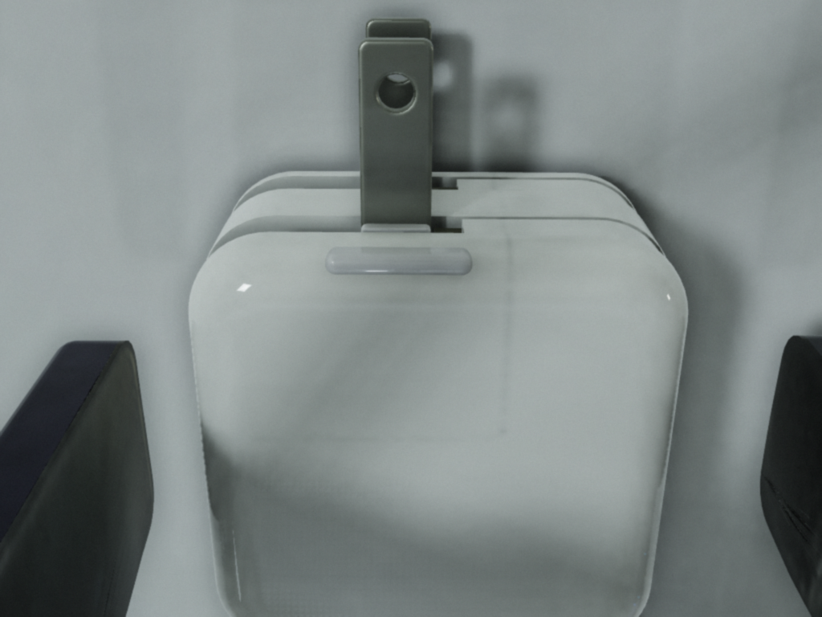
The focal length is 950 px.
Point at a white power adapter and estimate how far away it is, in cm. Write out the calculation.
Location: (512, 445)
Endpoints: (188, 316), (687, 316)
Size in pixels = 687 - 188 = 499 px
Actual size ≈ 4.3 cm
Distance from the camera = focal length × actual size / size in pixels = 950 × 4.3 / 499 = 8.2 cm
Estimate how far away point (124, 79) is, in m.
0.100
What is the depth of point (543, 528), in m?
0.090
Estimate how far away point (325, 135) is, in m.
0.103
